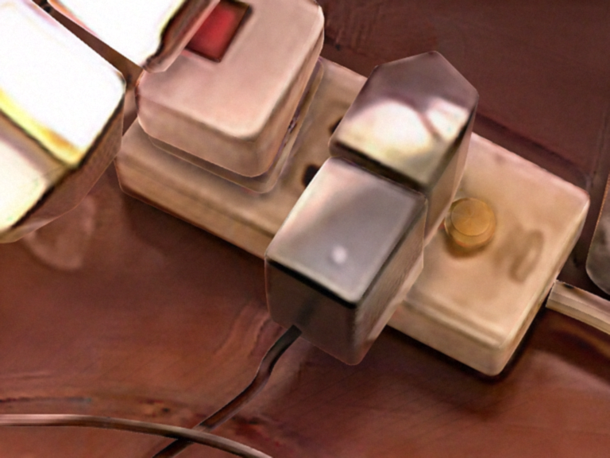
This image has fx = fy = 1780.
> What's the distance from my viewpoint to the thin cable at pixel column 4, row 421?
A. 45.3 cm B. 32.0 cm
A.
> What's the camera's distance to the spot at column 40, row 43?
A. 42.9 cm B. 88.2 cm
A.
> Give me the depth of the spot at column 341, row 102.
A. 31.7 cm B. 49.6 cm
B.
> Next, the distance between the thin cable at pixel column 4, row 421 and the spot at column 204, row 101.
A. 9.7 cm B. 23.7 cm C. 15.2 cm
A.
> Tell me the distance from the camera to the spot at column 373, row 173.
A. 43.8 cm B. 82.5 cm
A.
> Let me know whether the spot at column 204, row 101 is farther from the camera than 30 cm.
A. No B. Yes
B.
